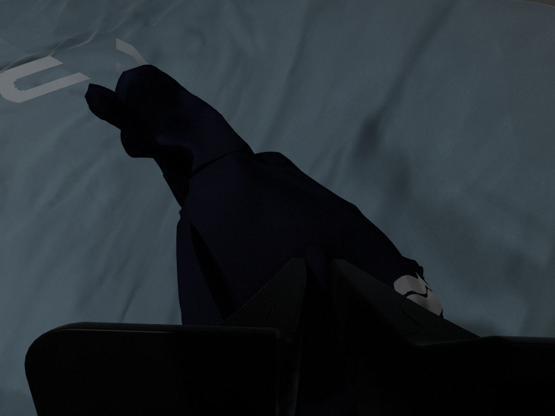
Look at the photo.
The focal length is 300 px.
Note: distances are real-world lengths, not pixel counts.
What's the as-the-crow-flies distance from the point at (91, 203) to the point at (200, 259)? Approximately 382 millimetres.
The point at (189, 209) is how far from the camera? Approximately 125 millimetres.
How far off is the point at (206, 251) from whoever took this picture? Approximately 121 millimetres.
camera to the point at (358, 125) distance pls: Approximately 397 millimetres.
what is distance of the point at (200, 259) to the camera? Approximately 114 millimetres.
